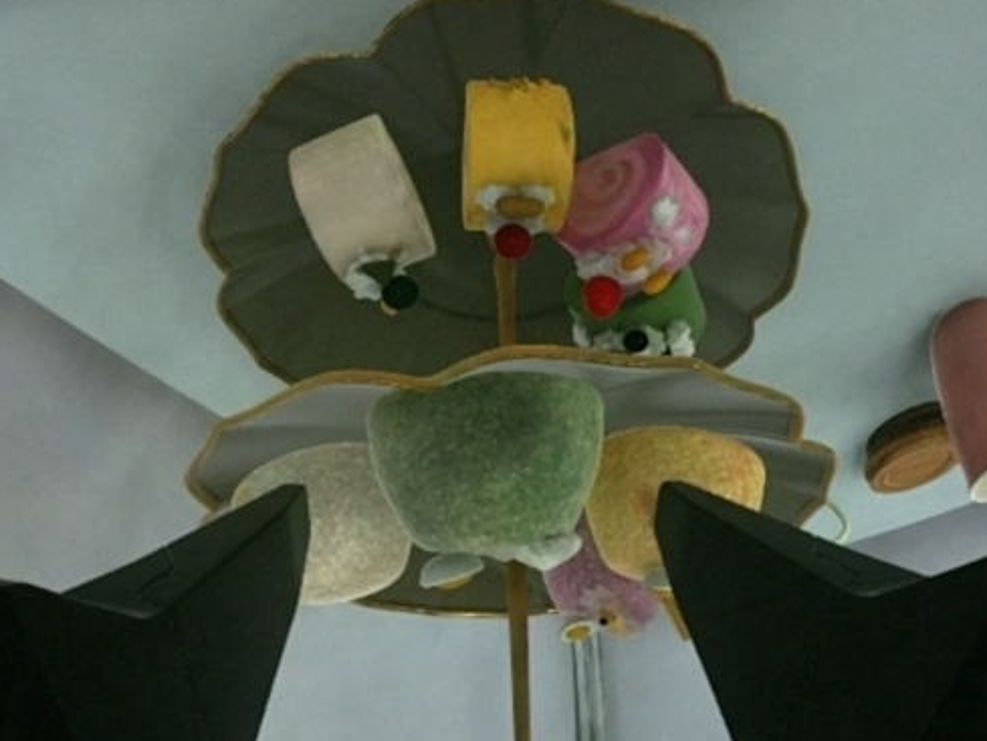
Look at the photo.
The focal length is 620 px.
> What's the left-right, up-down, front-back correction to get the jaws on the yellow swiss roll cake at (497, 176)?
Right: 0.010 m / up: 0.061 m / forward: 0.100 m.
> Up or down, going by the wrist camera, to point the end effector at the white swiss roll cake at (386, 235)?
Up.
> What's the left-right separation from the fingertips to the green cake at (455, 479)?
Left: 0.005 m.
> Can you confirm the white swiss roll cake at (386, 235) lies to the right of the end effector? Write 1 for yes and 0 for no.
0
